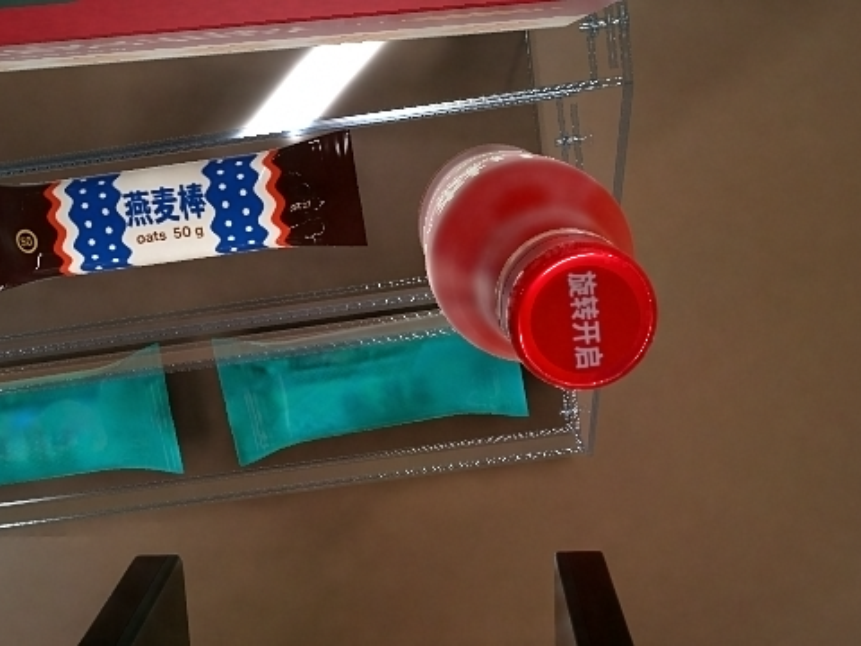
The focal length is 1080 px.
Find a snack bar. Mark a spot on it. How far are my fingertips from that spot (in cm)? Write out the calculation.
Where the fingertips would meet: at (372, 608), depth: about 16.6 cm
Snack bar: at (56, 223), depth: about 36.1 cm
Ahead = object depth - fingertip depth = 36.1 - 16.6 = 19.5 cm
Right of the fingertips: about -11.0 cm
Down from the fingertips: about -7.7 cm
Distance = sqrt(ahead^2 + right^2 + down^2) = sqrt(19.5^2 + (-11.0)^2 + (-7.7)^2) = 23.7 cm
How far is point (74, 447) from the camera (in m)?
0.451
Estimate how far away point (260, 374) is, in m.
0.449
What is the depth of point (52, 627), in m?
0.492
